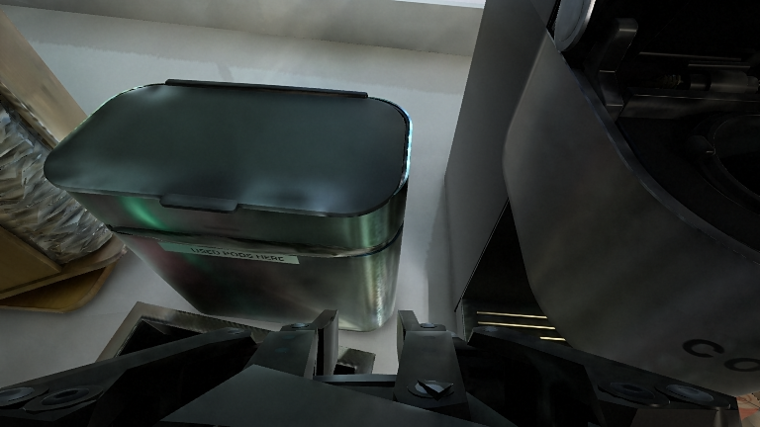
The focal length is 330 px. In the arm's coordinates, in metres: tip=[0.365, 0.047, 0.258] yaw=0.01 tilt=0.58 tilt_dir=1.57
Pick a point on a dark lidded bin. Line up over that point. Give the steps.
Dark lidded bin: pixel (202, 169)
Where the gripper would land: (373, 406)
Gap right in the image ≈ -0.109 m
Gap up in the image ≈ 0.101 m
Image right, in the arm's axes = (cos(yaw), sin(yaw)) = (cos(0.01), sin(0.01)) = (1.000, 0.010)
Image up, in the arm's axes = (-sin(yaw), cos(yaw)) = (-0.010, 1.000)
Move = gap right × image right + gap up × image up = -0.109 × (1.000, 0.010) + 0.101 × (-0.010, 1.000) = (-0.110, 0.100) m
Target = tip + move = (0.365, 0.047) + (-0.110, 0.100) = (0.255, 0.147) m
Length of the move = √((-0.110)² + 0.100²) = 0.149 m
Already lined up (within 0.02 m)? 0.149 ≥ 0.02, so no
